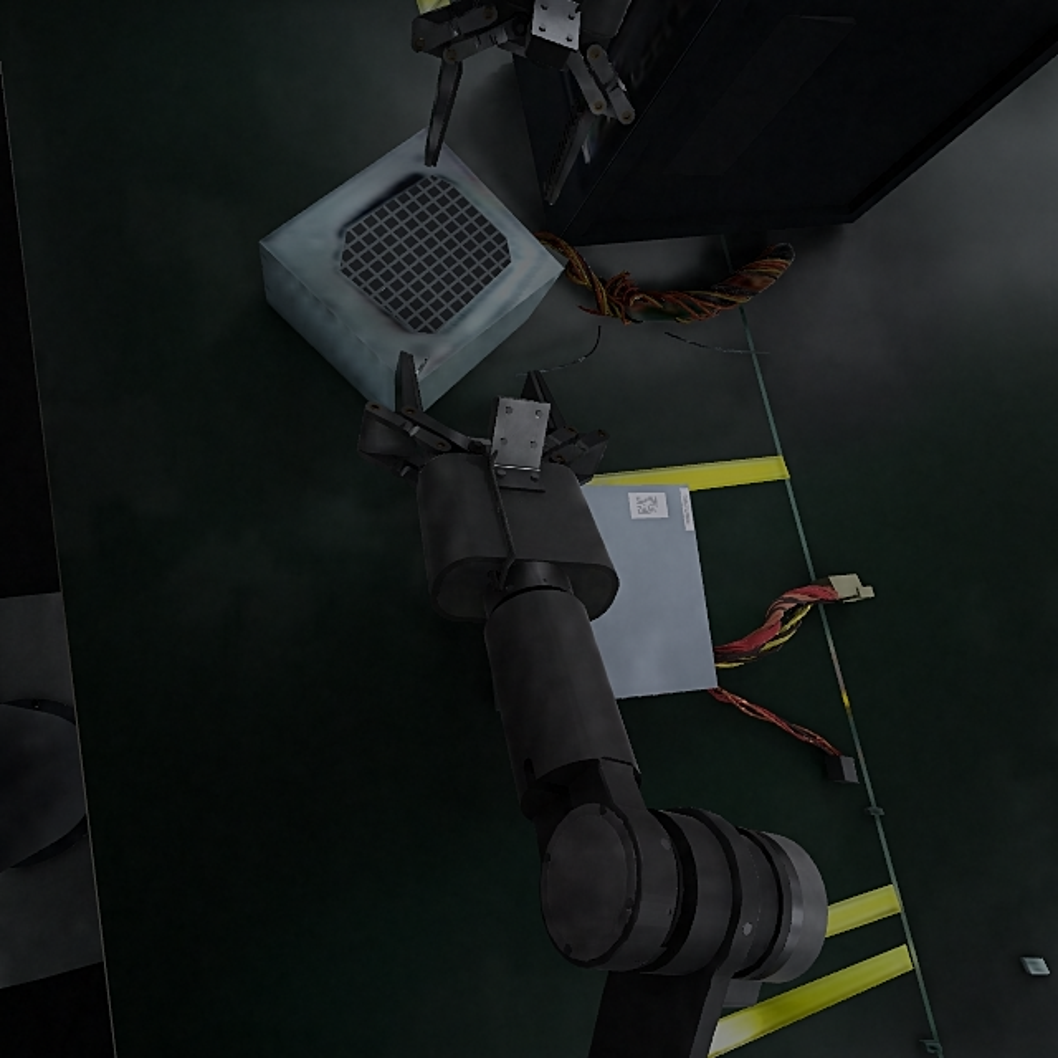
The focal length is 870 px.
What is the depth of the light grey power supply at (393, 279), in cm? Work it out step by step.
True size ~ 17.6 cm
Edge pixels: (318, 351), (489, 189)
Size in the image = sqrt((489 - 318)**2 + (351 - 189)**2) = 236 px
Depth = focal length * true size / size in the image = 870 * 17.6 / 236 = 64.9 cm
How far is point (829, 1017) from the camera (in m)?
0.682
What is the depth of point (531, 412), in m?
0.439
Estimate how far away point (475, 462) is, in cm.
44.5
